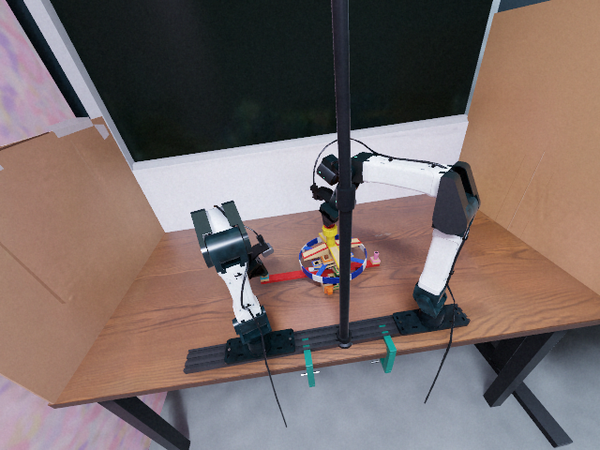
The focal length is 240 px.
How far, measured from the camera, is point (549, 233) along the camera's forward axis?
86.9cm

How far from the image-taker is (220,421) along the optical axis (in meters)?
1.213

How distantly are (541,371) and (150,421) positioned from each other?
1.838 m

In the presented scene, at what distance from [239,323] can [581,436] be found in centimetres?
156.0

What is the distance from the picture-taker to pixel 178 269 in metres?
1.085

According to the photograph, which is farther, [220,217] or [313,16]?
[313,16]

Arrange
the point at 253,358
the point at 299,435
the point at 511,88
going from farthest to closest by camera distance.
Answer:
the point at 299,435
the point at 511,88
the point at 253,358

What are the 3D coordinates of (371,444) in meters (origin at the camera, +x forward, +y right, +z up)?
(1.074, 0.322, -0.988)

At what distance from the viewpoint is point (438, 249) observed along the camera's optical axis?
552mm

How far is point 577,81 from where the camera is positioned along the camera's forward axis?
0.724m

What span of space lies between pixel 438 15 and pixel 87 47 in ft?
4.571

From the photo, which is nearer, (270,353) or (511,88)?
(270,353)

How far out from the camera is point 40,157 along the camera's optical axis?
737 millimetres

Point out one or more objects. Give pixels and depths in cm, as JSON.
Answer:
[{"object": "red-edged wooden block", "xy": [319, 253], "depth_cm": 86.0}, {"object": "plank", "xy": [283, 277], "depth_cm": 89.4}, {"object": "flywheel", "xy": [334, 279], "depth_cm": 79.4}]

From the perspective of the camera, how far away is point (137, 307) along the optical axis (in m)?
0.927

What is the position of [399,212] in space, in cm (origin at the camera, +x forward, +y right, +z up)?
(125.2, 52.3, 6.6)

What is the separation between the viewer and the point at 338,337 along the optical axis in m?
0.681

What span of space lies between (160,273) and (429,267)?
107.3 cm
